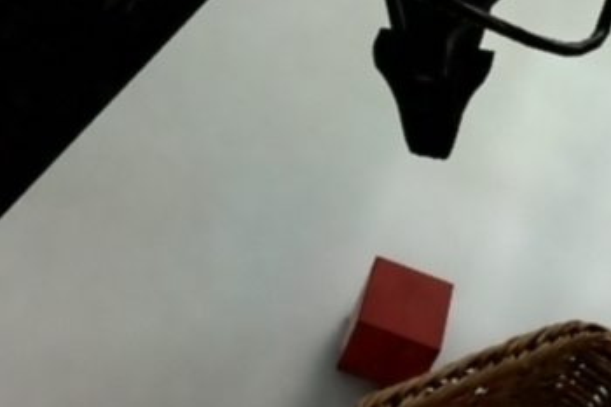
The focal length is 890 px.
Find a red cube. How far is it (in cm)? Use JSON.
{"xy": [405, 339], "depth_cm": 48.9}
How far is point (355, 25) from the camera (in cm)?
77.4
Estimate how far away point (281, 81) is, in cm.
68.9
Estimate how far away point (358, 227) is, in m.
0.604
